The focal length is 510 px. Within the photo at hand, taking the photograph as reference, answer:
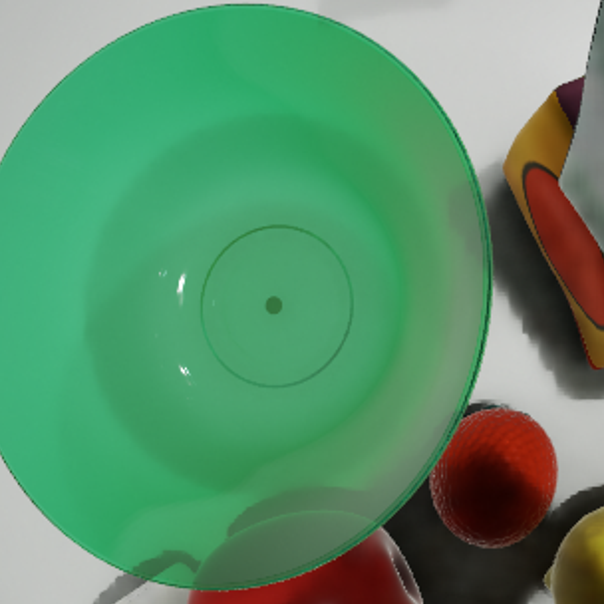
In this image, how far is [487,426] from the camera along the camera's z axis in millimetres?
141

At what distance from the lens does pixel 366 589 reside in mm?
121

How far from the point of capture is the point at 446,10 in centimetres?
19.0

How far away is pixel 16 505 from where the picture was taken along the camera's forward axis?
23.3cm

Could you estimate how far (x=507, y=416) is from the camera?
144mm

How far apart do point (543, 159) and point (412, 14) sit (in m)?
0.113

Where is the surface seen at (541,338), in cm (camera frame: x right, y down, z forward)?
(8.5, 1.0, 16.8)

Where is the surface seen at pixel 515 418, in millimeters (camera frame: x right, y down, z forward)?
(65, 34, 142)

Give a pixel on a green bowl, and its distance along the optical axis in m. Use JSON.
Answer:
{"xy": [265, 418], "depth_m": 0.187}

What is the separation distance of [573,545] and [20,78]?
0.356 meters

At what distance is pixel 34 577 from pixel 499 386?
25.9cm

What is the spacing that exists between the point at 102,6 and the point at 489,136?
0.220 m

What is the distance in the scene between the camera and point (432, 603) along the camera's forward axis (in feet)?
0.554

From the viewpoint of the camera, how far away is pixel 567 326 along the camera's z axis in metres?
0.166

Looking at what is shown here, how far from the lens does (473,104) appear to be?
0.184 m

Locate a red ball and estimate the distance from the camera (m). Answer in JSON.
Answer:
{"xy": [481, 491], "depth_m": 0.126}
